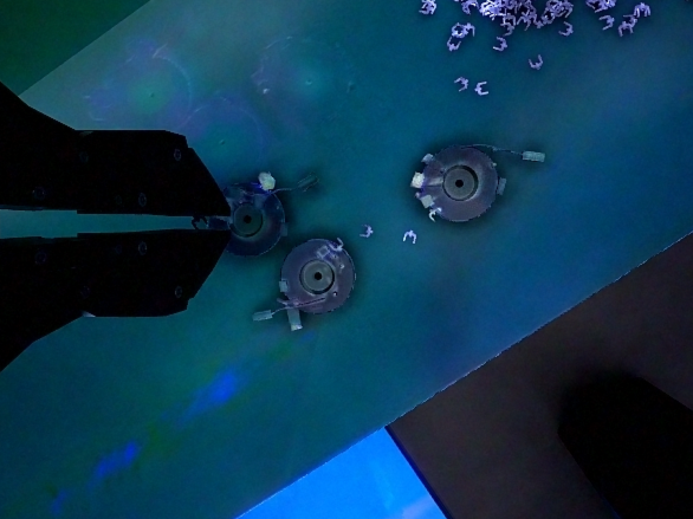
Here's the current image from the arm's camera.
Operator: Guess how far point (x=45, y=53) is from the lens. Write numbers in words.
Robot: Ten inches.
Operator: Distance from point (x=38, y=306) to point (x=387, y=421)? Write numbers in words.
Robot: Eight inches.
Operator: From the camera's point of view, is point (x=387, y=421) or point (x=38, y=306) farther away?
Robot: Point (x=387, y=421).
Operator: Is point (x=581, y=293) located more distant from the camera compared to point (x=133, y=159)? Return a boolean.
Robot: True
Operator: Depth of point (x=220, y=167) from the viewer? Write numbers in words.
Robot: Ten inches.
